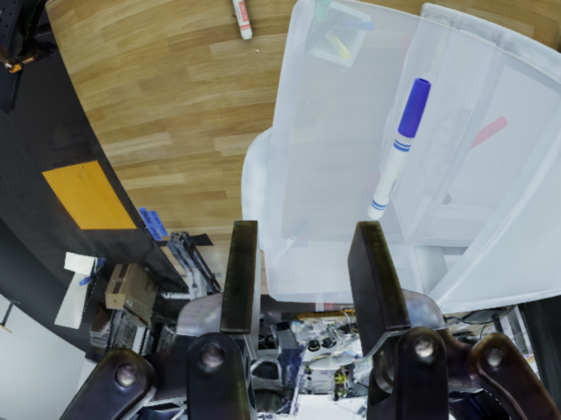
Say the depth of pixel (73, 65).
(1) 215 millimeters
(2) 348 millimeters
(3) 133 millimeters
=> 2
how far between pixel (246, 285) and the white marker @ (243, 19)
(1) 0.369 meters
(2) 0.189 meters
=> 1
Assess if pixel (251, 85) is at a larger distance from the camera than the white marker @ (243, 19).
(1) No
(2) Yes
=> 2
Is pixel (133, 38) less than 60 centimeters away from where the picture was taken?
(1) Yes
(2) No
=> 1
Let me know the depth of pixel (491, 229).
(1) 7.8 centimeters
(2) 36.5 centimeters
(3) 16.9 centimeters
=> 3
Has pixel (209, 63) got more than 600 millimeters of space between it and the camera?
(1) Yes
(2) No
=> 2
